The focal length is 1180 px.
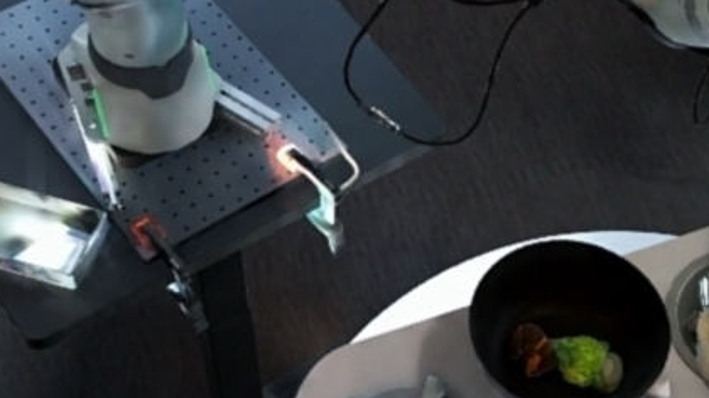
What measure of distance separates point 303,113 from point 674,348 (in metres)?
0.70

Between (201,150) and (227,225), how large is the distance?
113 millimetres

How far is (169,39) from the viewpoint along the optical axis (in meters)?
1.41

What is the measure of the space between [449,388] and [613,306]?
16.3 centimetres

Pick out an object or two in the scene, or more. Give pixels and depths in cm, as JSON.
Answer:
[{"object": "black bowl", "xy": [605, 282], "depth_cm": 102.5}, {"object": "green plush toy", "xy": [583, 365], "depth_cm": 98.0}]

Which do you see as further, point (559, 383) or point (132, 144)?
point (132, 144)

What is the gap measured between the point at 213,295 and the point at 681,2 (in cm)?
92.3

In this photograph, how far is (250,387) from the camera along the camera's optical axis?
81.67 inches

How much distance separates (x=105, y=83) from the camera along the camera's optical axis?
1.46m

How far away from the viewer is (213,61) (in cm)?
164.7

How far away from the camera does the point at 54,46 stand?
5.434 ft

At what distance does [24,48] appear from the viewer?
1.65 metres

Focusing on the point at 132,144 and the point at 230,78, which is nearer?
the point at 132,144

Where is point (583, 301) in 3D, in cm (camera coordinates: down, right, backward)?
(9.1, 20.4, -103.8)

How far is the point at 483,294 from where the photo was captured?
1000 mm

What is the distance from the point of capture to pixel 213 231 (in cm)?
149.7

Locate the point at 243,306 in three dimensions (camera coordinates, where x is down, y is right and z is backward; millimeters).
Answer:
(169, -171, -1872)
